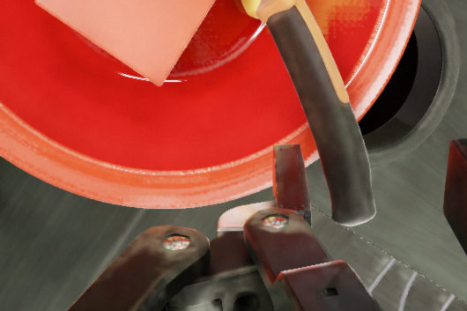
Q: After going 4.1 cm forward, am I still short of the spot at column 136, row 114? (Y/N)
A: Y
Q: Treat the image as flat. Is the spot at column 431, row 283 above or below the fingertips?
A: below
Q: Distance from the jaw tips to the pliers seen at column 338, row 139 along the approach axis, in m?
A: ~0.054 m
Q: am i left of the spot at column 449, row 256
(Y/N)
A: Y
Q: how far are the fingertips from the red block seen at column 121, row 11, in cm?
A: ~10.4 cm
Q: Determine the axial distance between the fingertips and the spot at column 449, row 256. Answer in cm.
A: ~12.4 cm
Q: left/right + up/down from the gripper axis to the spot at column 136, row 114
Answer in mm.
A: left by 75 mm and down by 17 mm
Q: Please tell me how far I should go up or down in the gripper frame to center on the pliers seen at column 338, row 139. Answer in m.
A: down by 0.013 m
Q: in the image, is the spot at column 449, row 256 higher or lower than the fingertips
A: lower
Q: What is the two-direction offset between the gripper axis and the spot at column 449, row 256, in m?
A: right by 0.067 m and down by 0.107 m
